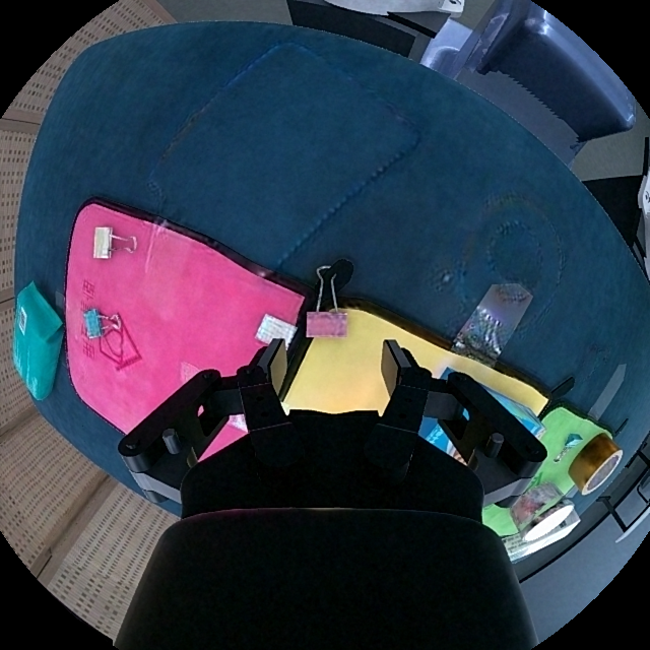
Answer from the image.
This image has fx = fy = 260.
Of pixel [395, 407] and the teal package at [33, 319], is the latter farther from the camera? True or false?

true

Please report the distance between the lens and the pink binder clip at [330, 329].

0.201 metres

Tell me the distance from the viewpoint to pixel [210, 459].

0.063 metres

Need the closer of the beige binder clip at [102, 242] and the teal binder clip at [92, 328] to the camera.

the beige binder clip

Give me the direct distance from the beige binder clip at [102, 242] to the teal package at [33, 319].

0.175 metres

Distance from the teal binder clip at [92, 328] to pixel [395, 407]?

0.317 metres

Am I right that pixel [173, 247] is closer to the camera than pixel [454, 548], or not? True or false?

false

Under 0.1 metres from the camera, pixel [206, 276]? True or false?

false

